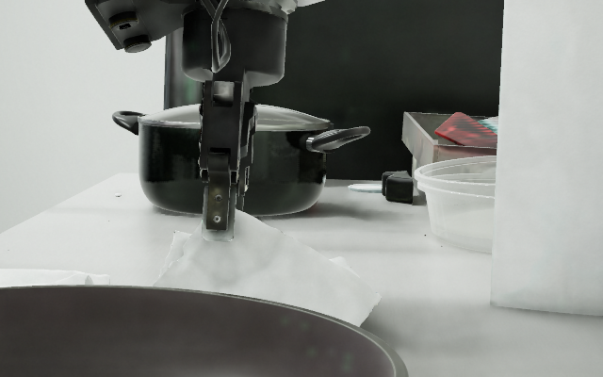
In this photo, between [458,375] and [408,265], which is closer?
[458,375]

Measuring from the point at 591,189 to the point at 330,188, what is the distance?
81.8 cm

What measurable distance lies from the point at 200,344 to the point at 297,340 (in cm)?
6.5

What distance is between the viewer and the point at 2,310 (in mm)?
615

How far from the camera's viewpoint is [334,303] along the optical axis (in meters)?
0.729

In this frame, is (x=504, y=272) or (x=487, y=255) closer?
(x=504, y=272)

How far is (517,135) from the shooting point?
85.2cm

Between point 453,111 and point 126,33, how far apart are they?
3.556 ft

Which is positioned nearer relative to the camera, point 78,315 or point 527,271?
point 78,315

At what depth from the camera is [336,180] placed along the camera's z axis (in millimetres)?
1740

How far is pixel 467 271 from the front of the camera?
101.2 cm

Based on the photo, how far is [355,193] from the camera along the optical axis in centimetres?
157.6

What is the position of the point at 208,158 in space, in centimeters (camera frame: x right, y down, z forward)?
(-6.1, -1.9, 70.8)

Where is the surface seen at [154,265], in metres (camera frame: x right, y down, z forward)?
(-0.136, 0.071, 1.004)

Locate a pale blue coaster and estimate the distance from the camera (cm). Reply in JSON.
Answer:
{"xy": [371, 188], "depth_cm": 161.5}

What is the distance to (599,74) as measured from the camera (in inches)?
32.58

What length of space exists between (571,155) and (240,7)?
28.6cm

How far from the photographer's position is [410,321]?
2.666 feet
